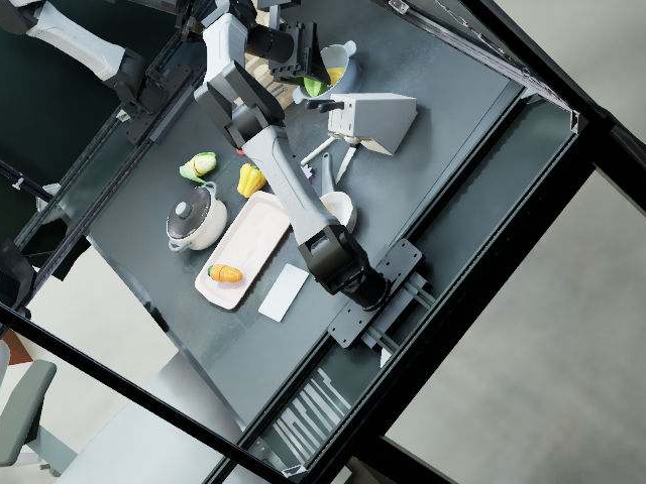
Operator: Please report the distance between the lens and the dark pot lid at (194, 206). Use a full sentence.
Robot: The dark pot lid at (194, 206) is at a depth of 2.97 m.
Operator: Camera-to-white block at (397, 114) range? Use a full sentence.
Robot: The white block at (397, 114) has a depth from the camera of 2.74 m.
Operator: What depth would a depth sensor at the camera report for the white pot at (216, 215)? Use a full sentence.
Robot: Looking through the camera, the white pot at (216, 215) is about 2.96 m away.
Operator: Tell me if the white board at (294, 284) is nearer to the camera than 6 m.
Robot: yep
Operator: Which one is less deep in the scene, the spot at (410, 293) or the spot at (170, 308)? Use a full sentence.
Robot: Between the spot at (170, 308) and the spot at (410, 293), the nearer to the camera turns out to be the spot at (410, 293).
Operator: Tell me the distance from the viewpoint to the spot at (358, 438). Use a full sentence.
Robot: Seen from the camera, the spot at (358, 438) lies at a depth of 2.49 m.
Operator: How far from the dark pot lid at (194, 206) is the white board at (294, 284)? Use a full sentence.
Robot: The straight-line distance between the white board at (294, 284) and the dark pot lid at (194, 206) is 0.32 m.
